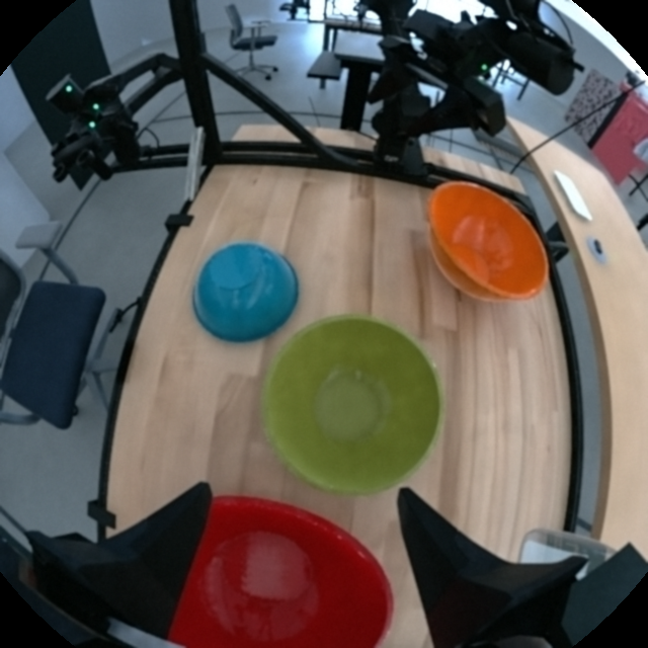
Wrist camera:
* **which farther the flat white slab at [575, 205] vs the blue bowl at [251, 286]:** the flat white slab
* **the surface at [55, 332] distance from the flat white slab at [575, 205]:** 1.625 metres
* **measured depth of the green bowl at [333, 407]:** 0.333 metres
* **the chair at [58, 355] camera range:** 0.614 metres
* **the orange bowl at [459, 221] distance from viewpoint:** 0.436 metres
